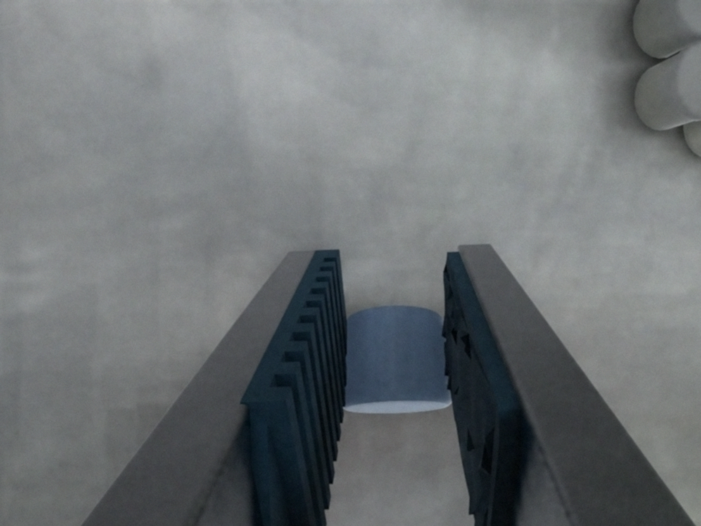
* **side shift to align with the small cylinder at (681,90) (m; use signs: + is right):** 0.080
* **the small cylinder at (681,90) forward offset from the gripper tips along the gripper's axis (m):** 0.061
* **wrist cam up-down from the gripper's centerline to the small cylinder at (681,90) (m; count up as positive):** 0.036
